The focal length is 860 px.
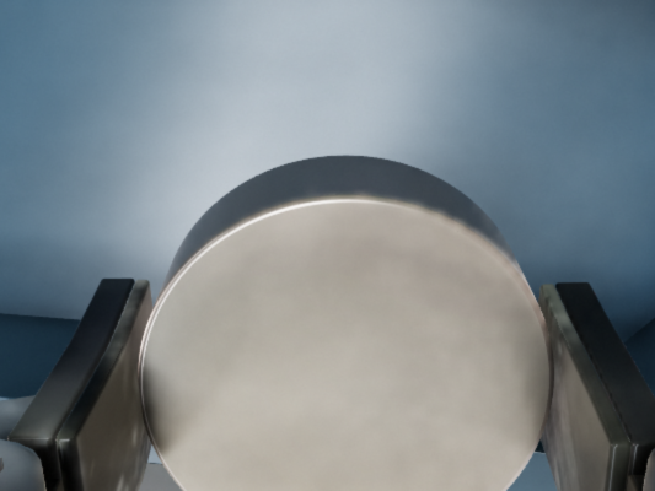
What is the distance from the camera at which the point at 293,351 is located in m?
0.109

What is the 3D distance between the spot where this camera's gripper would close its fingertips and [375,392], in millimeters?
20

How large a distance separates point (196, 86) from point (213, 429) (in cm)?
10.5

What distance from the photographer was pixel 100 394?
9.7cm

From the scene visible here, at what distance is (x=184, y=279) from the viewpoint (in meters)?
0.106

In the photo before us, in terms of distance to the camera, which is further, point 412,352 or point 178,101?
point 178,101

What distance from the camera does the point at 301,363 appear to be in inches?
4.31

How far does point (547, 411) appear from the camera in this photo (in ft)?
0.370

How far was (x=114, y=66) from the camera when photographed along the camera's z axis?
0.201 m

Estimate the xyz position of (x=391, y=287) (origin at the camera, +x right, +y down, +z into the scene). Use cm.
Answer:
(0.8, 0.5, 10.6)

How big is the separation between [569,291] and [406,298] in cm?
2.7

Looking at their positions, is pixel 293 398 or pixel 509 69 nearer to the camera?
pixel 293 398

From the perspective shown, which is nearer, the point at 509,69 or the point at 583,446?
the point at 583,446

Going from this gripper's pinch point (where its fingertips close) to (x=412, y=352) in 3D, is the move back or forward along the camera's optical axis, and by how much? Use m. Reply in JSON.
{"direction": "back", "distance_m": 0.021}

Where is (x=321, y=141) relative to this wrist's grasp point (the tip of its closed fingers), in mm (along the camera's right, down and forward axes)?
(-4, -37, 67)

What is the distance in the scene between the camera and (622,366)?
100mm

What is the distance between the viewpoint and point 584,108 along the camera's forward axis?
18.0cm

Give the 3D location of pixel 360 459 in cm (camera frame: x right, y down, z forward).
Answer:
(0.4, 2.9, 11.5)

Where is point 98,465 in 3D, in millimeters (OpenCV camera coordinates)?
(-25, 25, 97)

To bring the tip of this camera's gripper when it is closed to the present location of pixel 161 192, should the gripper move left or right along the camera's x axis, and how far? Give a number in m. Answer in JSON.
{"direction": "left", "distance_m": 0.044}

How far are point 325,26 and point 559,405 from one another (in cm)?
10.6

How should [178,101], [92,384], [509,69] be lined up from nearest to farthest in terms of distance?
[92,384], [509,69], [178,101]

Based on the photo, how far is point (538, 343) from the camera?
109mm

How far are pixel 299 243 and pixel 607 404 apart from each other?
40mm

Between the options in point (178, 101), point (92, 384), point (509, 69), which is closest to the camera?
point (92, 384)

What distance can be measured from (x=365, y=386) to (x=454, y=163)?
0.301ft

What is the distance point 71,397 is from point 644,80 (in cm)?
13.3
